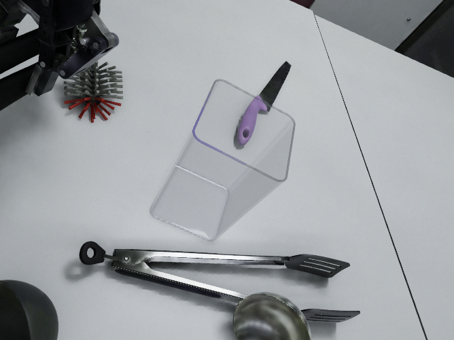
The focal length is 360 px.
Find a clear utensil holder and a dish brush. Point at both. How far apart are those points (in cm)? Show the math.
Clear utensil holder: pixel (230, 142), depth: about 46.5 cm
Dish brush: pixel (92, 80), depth: about 50.7 cm
Offset in the image plane: about 21.3 cm
Depth offset = 50.7 - 46.5 = 4.2 cm
Straight-line distance = sqrt(offset in the image plane^2 + depth offset^2) = sqrt(21.3^2 + 4.2^2) = 21.7 cm
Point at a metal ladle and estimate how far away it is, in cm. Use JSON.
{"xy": [281, 332], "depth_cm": 41.5}
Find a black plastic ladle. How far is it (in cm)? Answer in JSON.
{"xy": [30, 324], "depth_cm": 26.1}
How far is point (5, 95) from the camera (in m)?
0.33
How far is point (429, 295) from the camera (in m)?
0.59
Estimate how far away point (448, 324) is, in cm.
57.3
